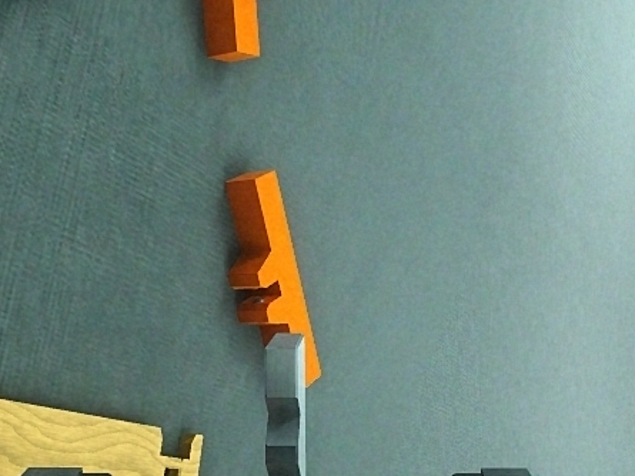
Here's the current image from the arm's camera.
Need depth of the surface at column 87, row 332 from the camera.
It's roughly 336 millimetres from the lens.
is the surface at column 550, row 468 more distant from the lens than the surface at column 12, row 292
Yep.
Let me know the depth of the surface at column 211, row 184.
The depth is 399 millimetres.
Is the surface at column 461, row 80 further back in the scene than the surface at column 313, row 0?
Yep.
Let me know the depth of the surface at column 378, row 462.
505 millimetres from the camera.
